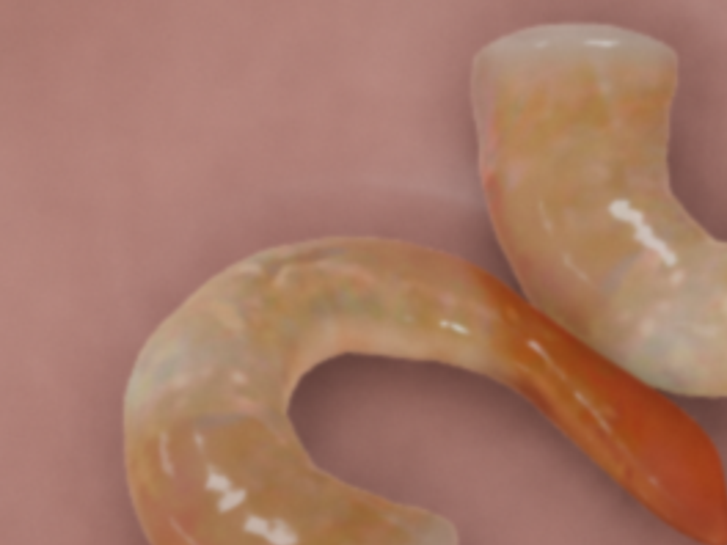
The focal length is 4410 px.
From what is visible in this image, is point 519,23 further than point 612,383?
Yes

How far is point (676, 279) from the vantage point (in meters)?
0.378

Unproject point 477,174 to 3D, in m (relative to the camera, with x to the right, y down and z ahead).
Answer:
(0.010, -0.009, 0.399)

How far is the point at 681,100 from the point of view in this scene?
39.8 centimetres

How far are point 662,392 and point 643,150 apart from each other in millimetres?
21

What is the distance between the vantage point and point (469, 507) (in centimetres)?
37.8

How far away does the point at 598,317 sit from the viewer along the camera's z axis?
14.99 inches

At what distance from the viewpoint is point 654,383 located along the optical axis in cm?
38.1

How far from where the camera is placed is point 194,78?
1.313 ft

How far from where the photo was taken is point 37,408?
0.381m

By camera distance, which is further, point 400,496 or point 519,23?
point 519,23

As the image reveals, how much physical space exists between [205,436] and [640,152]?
4.8 cm

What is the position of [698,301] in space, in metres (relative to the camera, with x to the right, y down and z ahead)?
(0.028, 0.002, 0.377)

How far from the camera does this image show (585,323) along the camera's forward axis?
1.253 ft

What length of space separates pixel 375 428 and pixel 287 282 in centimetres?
1.5
